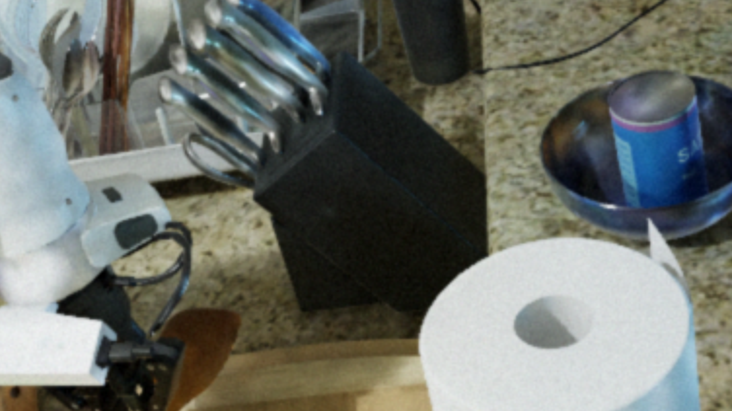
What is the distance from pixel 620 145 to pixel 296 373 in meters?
0.350

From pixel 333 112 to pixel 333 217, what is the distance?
9.8 cm

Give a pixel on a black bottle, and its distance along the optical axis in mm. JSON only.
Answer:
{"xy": [440, 43], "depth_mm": 1625}

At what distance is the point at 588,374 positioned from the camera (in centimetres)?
72.6

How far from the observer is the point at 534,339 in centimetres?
79.2

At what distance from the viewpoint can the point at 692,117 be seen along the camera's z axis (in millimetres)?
1169

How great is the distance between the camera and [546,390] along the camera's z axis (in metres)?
0.723

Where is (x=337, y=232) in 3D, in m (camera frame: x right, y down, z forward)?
(-0.025, 0.024, 1.323)

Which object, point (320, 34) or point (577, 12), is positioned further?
point (320, 34)

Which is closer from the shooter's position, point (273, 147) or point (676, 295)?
point (676, 295)

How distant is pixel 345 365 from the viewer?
1297mm

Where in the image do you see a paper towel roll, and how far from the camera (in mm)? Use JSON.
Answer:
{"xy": [522, 408], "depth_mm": 717}

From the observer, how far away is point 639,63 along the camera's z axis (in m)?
1.421

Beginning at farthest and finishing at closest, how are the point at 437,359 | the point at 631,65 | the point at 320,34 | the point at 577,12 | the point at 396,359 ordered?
the point at 320,34 → the point at 577,12 → the point at 631,65 → the point at 396,359 → the point at 437,359

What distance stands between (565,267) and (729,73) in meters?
0.653

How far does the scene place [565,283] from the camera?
2.569 feet

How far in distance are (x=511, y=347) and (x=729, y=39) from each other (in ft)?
2.511

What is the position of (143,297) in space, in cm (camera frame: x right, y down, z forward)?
(-22.1, 9.1, 148.0)

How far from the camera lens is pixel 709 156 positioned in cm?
127.2
